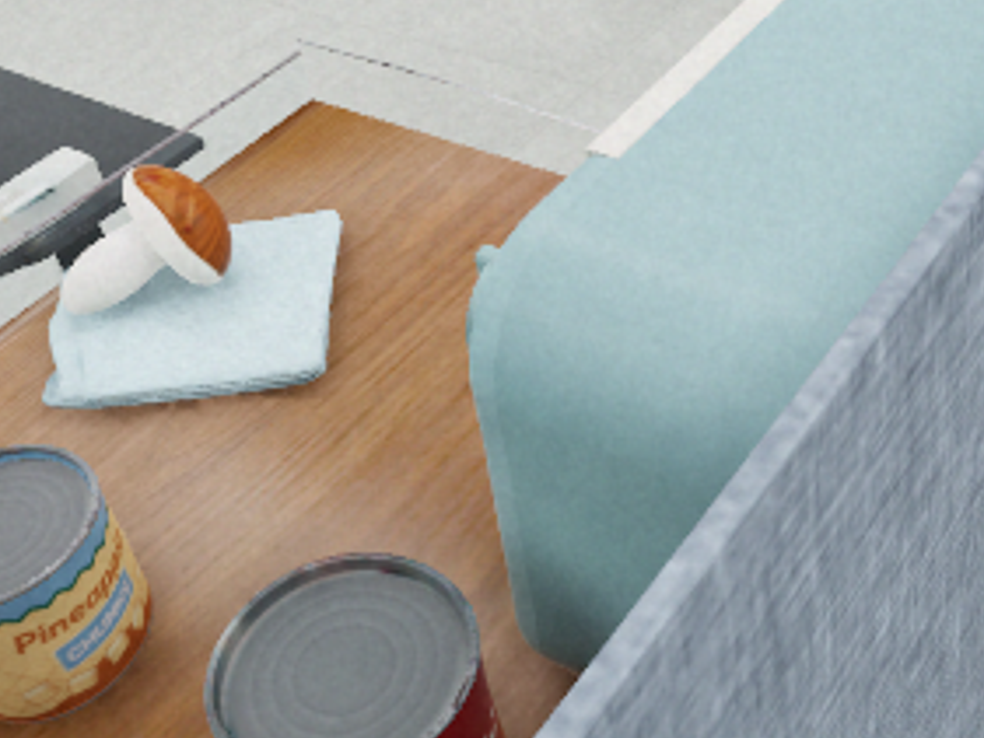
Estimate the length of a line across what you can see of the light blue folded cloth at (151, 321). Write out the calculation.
Physical size ≈ 11.9 cm
Endpoints: (49, 337), (328, 295)
Size in the image = √((328 - 49)² + (337 - 295)²) = 282 px
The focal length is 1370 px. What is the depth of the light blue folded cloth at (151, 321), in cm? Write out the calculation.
Depth = focal length × physical size / size in the image = 1370 × 11.9 / 282 = 57.8 cm
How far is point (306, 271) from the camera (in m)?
0.580
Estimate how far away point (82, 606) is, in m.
0.416
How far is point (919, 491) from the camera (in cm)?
29.1
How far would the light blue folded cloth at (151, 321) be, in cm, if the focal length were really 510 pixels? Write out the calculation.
Depth = focal length × physical size / size in the image = 510 × 11.9 / 282 = 21.5 cm
